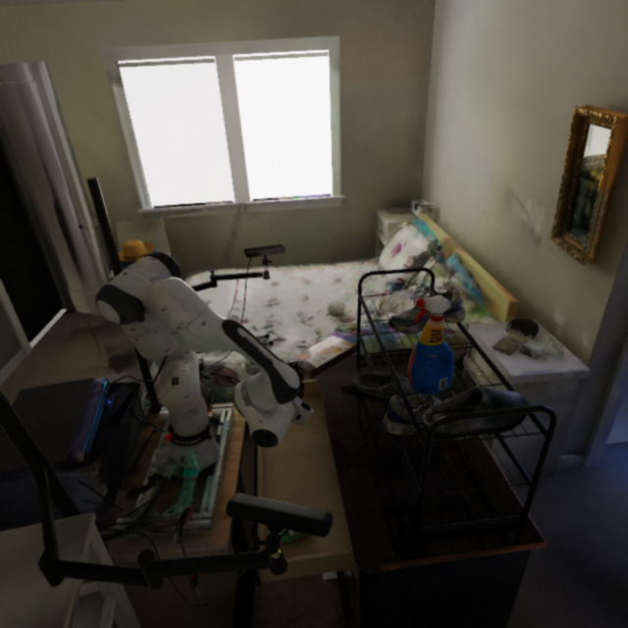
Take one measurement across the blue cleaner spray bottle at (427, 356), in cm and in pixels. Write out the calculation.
True span ≈ 10.6 cm
Endpoints: (410, 356), (453, 356)
Span in the image = 453 − 410 = 43 px
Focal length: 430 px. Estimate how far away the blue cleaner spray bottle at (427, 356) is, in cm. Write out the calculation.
Distance = focal length × true span ÷ span in the image = 430 × 10.6 ÷ 43 = 106.0 cm
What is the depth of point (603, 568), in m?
1.77
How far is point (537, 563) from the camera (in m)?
1.80
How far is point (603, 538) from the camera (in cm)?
188.4
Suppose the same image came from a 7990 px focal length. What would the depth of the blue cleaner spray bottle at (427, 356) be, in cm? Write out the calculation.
Distance = focal length × true span ÷ span in the image = 7990 × 10.6 ÷ 43 = 1969.6 cm
